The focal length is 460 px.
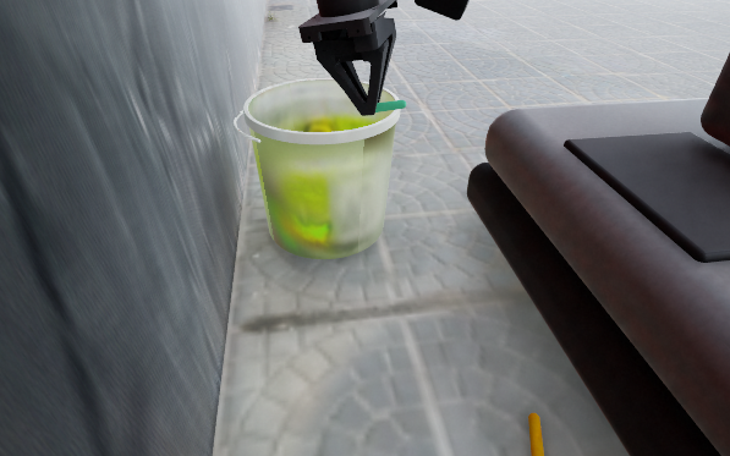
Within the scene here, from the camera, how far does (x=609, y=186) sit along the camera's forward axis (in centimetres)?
42.1

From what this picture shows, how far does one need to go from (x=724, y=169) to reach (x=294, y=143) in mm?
427

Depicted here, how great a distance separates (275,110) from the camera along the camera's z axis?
0.64 meters

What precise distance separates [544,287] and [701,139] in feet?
0.76

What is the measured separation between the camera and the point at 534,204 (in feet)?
1.59

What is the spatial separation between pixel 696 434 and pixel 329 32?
0.43 m

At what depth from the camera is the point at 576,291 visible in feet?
1.42

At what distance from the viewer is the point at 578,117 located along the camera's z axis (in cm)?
55.2

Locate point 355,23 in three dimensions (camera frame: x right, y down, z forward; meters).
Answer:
(-0.008, -0.168, 0.375)

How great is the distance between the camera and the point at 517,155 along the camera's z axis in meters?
0.52

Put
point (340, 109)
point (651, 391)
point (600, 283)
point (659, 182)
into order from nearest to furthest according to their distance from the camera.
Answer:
point (651, 391), point (600, 283), point (659, 182), point (340, 109)

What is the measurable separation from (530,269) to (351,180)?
0.23 m

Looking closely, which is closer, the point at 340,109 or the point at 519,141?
the point at 519,141

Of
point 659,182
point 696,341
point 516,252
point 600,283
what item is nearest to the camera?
point 696,341

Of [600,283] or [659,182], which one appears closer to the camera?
[600,283]

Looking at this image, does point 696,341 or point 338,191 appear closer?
point 696,341

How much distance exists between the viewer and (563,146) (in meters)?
0.49

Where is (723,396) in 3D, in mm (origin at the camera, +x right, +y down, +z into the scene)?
(217, 102, 279)

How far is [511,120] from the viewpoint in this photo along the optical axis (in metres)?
0.56

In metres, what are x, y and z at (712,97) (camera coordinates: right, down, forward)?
(0.341, -0.129, 0.452)

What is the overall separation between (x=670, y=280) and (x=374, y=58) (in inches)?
11.70

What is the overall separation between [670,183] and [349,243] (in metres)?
0.36

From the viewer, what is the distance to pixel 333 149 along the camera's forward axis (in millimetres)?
516
